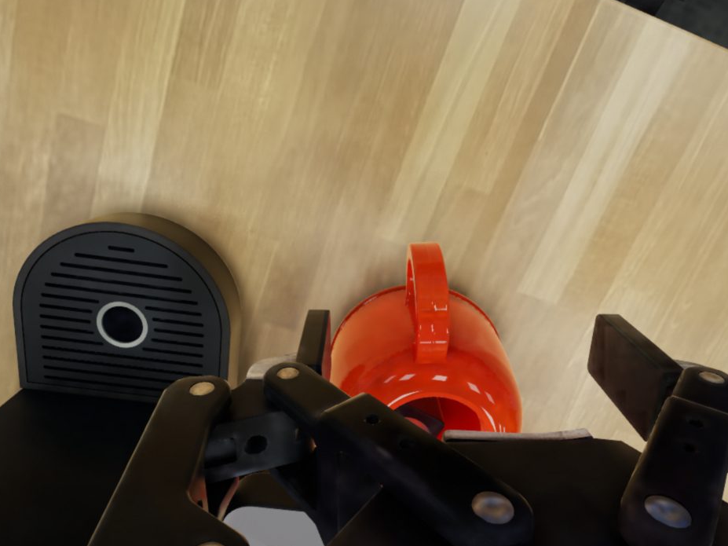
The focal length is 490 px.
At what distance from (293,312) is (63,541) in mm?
155

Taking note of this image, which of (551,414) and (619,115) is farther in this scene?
(551,414)

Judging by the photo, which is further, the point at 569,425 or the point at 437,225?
the point at 569,425

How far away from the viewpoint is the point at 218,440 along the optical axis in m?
0.106

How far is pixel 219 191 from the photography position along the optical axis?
0.920 ft

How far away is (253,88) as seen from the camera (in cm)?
26.3

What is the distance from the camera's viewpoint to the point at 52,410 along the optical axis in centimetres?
27.5

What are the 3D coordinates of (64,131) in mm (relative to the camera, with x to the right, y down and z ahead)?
(-165, -78, 270)

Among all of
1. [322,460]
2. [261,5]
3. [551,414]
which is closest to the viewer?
[322,460]

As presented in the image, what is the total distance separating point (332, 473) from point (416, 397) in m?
0.136

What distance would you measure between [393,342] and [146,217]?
156 mm

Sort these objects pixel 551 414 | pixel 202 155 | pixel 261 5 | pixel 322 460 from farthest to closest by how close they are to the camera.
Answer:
pixel 551 414
pixel 202 155
pixel 261 5
pixel 322 460

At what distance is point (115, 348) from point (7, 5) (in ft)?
0.613

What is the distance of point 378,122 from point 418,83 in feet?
0.097

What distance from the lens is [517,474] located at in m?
0.088

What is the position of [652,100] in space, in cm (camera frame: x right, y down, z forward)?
(15.8, -9.5, 26.4)

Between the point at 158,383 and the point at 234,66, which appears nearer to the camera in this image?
the point at 234,66

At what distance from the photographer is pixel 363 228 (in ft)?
0.942

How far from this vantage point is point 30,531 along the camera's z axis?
203mm

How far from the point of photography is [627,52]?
0.256 meters

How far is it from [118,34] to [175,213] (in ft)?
0.316

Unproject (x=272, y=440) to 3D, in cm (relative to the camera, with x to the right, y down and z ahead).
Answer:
(-2.1, 3.8, 11.1)

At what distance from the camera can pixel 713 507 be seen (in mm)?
72
